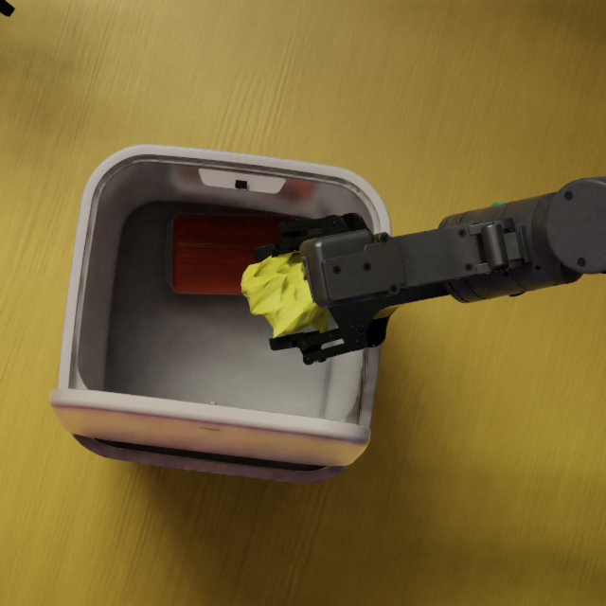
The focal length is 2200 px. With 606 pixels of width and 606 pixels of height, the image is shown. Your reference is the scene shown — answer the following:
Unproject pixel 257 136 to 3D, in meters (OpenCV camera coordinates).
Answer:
(-0.038, -0.138, 1.831)

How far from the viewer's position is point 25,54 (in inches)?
71.93

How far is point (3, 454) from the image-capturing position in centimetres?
180.9

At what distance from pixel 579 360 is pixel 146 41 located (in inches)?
17.66

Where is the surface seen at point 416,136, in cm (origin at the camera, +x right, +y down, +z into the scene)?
(9.5, -13.9, 183.6)

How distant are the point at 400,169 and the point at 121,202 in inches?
9.82

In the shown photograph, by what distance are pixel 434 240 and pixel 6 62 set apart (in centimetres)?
61.6

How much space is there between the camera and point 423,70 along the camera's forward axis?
1.840 meters

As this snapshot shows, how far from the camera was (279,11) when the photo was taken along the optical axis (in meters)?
1.837

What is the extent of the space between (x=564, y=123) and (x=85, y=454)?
1.591 ft

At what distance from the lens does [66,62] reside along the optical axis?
182.8cm

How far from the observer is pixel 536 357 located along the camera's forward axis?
6.007ft

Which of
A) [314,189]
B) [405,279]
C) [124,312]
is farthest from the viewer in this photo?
[124,312]

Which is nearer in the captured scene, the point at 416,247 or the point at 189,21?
the point at 416,247

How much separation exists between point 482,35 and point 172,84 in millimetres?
263

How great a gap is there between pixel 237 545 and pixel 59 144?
0.364m

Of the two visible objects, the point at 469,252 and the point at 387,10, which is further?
the point at 387,10

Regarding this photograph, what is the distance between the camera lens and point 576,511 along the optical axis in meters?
1.826

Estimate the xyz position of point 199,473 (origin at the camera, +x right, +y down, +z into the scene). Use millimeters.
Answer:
(-86, 141, 1815)

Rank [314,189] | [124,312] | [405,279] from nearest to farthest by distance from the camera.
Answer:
[405,279], [314,189], [124,312]

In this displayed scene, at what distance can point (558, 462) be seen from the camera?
71.93 inches

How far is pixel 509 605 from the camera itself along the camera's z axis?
5.969 feet

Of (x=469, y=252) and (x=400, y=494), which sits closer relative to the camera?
(x=469, y=252)
